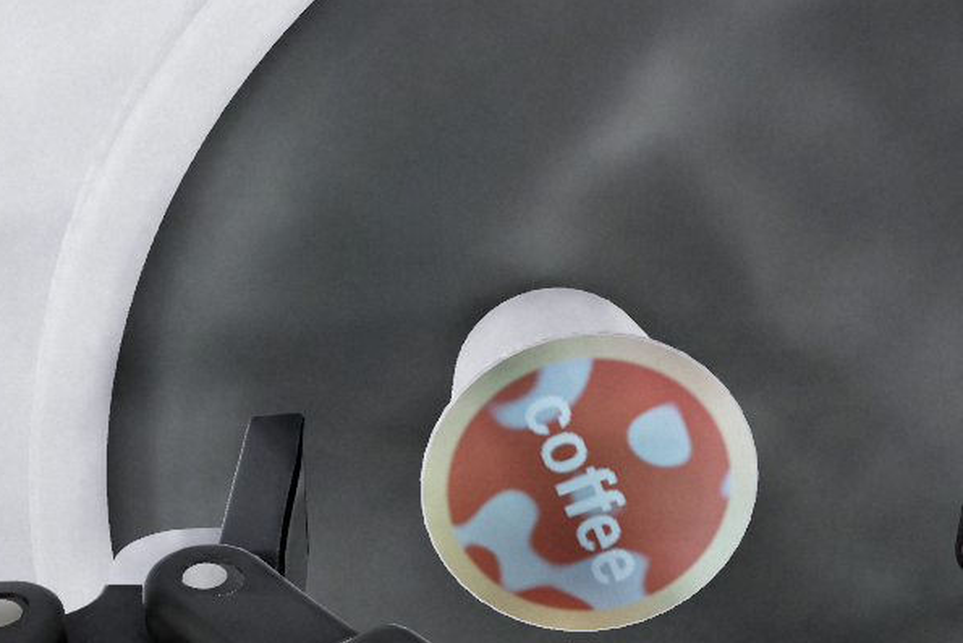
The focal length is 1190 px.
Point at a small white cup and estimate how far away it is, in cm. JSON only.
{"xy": [560, 528], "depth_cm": 18.4}
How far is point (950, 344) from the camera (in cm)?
21.7
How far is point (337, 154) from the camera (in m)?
0.209
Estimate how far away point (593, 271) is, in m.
0.215
